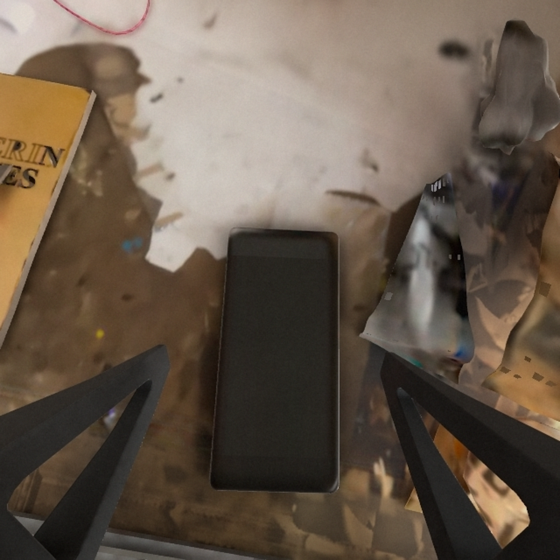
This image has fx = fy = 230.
> In the wrist camera, up or down from the end effector centerline, how far is the crumpled scrap near (516, 81)? No need to be exact.
up 0.14 m
> In gripper coordinates, how is the point at (35, 31) offset from the fingertips? No need to be exact.
left 0.21 m / up 0.19 m / forward 0.19 m
> how much left or right till im lined up with the black phone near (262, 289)
No need to be exact.
left 0.01 m
